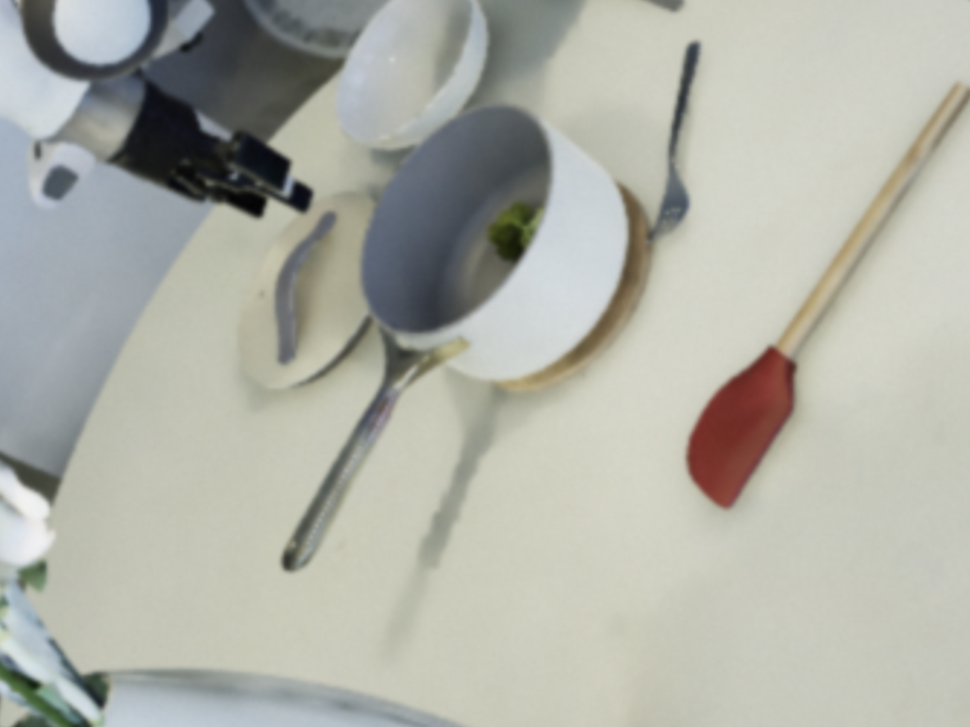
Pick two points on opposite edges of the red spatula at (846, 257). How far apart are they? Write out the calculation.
Physical size ≈ 32.4 cm
Edges: (698, 489), (959, 81)
Size in the image = sqrt((959 - 698)^2 + (489 - 81)^2) = 484 px
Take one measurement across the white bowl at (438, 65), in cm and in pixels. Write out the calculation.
Physical size ≈ 18.0 cm
Edges: (344, 134), (477, 1)
Size in the image = sqrt((477 - 344)^2 + (134 - 1)^2) = 188 px
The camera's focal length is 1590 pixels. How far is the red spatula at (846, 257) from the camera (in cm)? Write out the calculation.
Depth = focal length * physical size / size in the image = 1590 * 32.4 / 484 = 106.4 cm
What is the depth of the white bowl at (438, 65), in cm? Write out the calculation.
Depth = focal length * physical size / size in the image = 1590 * 18.0 / 188 = 152.2 cm
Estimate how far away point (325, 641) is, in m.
1.27
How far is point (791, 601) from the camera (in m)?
0.98
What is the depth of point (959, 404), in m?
0.96
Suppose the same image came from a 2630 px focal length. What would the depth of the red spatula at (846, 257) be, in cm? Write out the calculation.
Depth = focal length * physical size / size in the image = 2630 * 32.4 / 484 = 176.1 cm
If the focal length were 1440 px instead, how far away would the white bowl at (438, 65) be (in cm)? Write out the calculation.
Depth = focal length * physical size / size in the image = 1440 * 18.0 / 188 = 137.9 cm
